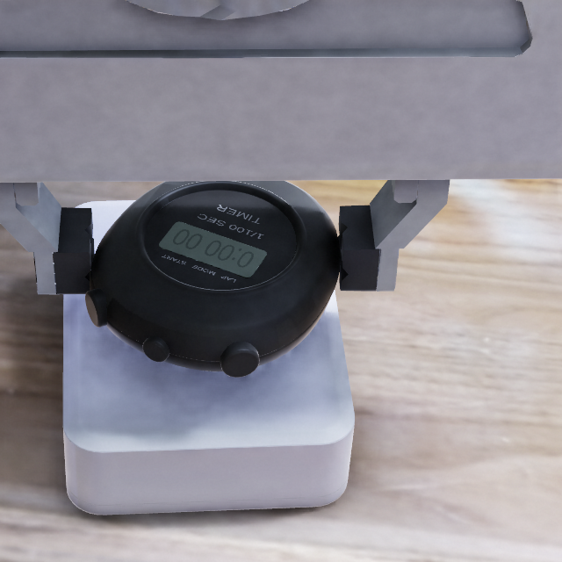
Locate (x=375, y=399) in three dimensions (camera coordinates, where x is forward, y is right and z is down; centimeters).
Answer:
(49.6, 2.7, 3.4)

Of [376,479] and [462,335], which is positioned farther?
[462,335]

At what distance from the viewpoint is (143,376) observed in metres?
0.46

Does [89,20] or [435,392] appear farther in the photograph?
[435,392]

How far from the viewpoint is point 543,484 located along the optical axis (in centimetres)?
47.6

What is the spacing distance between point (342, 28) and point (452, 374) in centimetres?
14.7

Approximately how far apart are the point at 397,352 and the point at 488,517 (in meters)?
0.07

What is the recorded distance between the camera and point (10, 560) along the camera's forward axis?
1.472ft

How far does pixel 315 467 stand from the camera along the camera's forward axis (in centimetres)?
45.4

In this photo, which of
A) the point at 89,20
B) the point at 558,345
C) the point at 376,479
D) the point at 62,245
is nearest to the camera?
the point at 89,20

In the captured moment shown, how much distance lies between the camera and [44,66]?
0.39 m

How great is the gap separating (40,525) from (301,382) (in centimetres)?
7.9

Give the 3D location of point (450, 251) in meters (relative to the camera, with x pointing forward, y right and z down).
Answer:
(0.544, 0.054, -0.009)

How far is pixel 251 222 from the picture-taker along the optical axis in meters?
0.46

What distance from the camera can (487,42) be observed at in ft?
1.30

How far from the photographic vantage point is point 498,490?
18.66 inches

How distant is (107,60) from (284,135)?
0.153 ft
